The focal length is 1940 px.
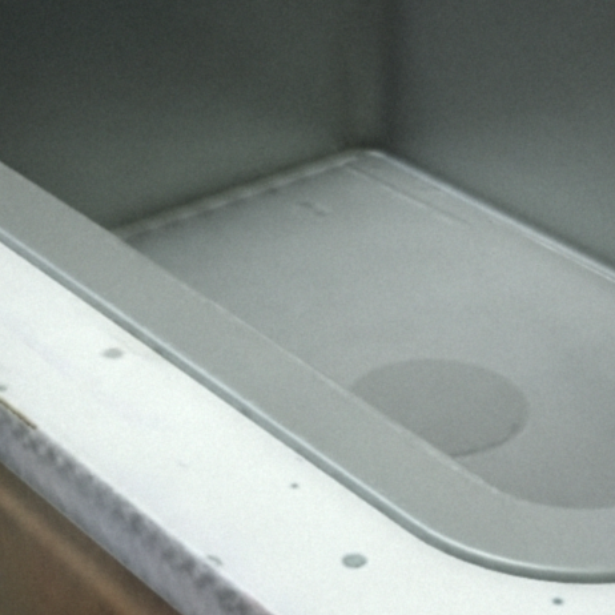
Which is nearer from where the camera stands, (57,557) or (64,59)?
(57,557)

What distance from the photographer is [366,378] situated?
0.407 meters

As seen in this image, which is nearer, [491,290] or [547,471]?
[547,471]

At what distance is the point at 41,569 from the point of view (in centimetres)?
28.9

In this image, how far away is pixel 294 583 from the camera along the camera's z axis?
0.782ft

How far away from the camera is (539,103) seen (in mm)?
455

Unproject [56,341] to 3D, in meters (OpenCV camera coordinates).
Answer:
(-0.037, 0.005, 0.289)

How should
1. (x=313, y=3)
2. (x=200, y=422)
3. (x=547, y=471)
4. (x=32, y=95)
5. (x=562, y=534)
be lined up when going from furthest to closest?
(x=313, y=3)
(x=32, y=95)
(x=547, y=471)
(x=200, y=422)
(x=562, y=534)

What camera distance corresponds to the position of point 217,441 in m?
0.266

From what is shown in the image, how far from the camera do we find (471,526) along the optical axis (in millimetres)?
246

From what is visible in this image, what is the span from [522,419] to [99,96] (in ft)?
0.427

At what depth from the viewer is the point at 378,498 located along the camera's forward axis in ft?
0.825

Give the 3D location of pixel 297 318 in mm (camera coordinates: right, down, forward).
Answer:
(-2, 3, 429)

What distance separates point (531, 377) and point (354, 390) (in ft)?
0.124

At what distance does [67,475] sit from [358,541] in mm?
44

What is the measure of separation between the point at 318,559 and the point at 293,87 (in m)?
0.258

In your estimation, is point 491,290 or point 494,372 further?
point 491,290

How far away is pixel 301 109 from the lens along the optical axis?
19.26 inches

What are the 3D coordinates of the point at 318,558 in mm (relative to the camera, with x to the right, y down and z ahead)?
(1, 31, 243)

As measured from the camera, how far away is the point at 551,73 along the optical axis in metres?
0.450

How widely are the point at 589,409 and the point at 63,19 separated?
0.148 meters

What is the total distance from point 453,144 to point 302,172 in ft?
0.131

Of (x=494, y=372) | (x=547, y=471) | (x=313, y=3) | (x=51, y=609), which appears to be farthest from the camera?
(x=313, y=3)
